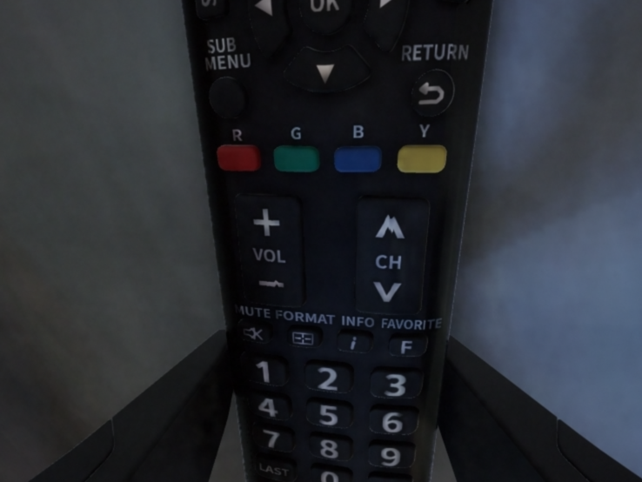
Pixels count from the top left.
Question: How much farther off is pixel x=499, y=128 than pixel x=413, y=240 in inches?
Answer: ~1.0 in

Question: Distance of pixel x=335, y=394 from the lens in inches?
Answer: ~3.2 in

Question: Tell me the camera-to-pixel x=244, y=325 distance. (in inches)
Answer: ~3.0 in

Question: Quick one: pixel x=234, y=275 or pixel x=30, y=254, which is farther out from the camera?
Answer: pixel x=30, y=254

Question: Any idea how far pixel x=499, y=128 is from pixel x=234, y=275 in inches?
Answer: ~2.9 in

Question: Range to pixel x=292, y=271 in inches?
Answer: ~2.7 in

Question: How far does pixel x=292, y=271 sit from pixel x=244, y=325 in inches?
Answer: ~0.7 in

